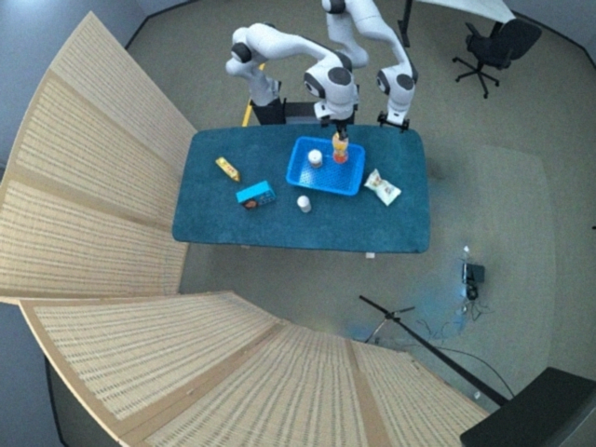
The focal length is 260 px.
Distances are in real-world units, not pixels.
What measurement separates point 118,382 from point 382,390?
0.919m

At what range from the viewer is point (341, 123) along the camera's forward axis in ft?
2.757

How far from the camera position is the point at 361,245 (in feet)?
3.947

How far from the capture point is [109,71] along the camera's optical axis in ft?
3.598

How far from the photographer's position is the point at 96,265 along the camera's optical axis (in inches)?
44.80

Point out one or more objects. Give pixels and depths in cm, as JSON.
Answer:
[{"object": "basket", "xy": [300, 141], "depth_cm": 126.5}, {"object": "white snack bag", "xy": [380, 184], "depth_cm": 119.8}, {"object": "drink bottle", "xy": [343, 145], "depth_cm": 100.9}, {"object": "blue box", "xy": [265, 194], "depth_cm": 121.6}]

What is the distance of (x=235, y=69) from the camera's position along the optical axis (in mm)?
1131

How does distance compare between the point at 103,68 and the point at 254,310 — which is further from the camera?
the point at 254,310

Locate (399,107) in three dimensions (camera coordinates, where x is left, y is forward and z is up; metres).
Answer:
(-0.396, 0.874, 0.450)

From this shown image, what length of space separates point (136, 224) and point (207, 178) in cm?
59.0

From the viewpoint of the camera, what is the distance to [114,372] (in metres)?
0.429

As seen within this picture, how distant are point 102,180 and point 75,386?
1.217 metres

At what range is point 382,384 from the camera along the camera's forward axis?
3.016ft

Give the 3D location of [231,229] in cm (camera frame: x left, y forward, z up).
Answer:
(35.0, 131.9, -3.2)

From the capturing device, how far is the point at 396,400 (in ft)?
2.460

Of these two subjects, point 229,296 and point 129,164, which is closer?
point 129,164

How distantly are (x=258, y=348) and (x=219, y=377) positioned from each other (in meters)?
0.409

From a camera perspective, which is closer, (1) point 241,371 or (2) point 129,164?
(1) point 241,371
